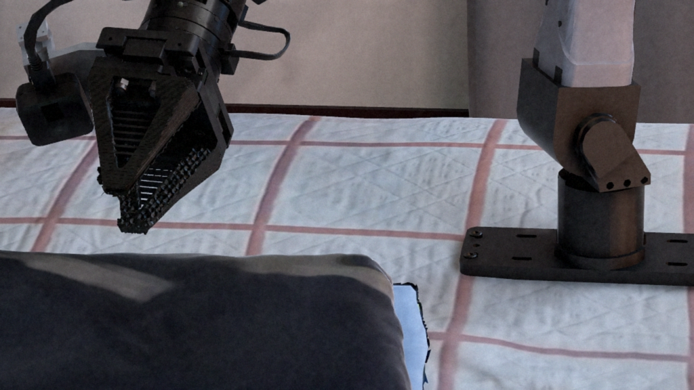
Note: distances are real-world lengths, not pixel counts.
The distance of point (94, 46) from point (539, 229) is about 1.3 feet.
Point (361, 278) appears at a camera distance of 4.1 feet.
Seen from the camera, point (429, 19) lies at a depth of 9.5 feet.
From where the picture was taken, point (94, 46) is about 4.4 feet away.
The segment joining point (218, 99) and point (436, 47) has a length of 5.2 feet.
